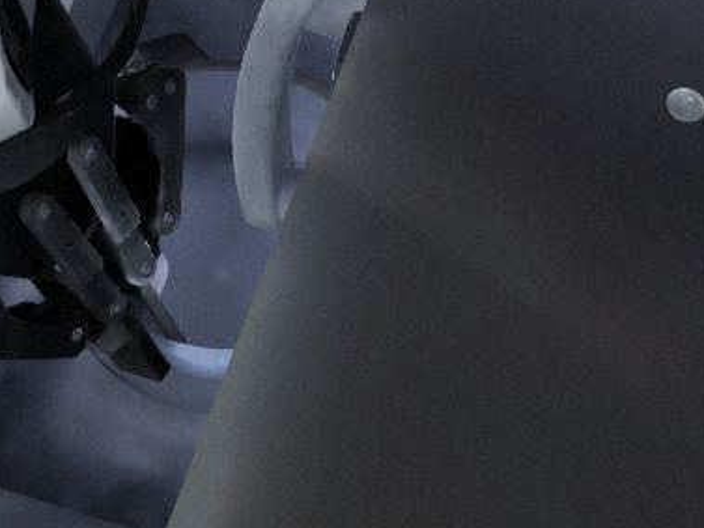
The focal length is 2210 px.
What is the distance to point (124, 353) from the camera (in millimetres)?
783

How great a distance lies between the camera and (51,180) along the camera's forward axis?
71.9 centimetres

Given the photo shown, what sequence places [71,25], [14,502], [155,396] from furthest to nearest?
[155,396]
[14,502]
[71,25]

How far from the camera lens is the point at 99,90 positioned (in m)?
0.67

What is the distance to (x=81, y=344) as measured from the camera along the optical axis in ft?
2.44

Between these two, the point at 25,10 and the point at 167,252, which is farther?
the point at 167,252

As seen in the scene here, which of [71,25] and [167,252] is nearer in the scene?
[71,25]

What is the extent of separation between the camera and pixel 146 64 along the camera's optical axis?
0.75 meters

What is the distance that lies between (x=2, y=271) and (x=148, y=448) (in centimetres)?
14.0

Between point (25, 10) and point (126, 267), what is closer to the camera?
point (25, 10)

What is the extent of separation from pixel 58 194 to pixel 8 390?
13.7cm

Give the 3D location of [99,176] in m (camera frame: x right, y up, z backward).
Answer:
(-0.081, 0.028, -0.725)

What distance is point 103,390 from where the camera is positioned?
2.763ft

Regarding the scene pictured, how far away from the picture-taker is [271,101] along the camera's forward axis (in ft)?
1.58

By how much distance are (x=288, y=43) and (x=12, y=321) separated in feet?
0.92

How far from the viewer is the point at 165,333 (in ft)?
2.56

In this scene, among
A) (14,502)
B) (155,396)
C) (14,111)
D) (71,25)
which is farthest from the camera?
(155,396)

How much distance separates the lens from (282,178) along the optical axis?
1.700 feet

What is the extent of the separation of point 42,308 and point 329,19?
0.32 meters

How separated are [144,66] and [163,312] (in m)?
0.09

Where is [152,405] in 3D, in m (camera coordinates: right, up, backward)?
(-0.075, -0.053, -0.841)

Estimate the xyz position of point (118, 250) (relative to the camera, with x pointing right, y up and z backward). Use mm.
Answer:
(-78, 4, -749)
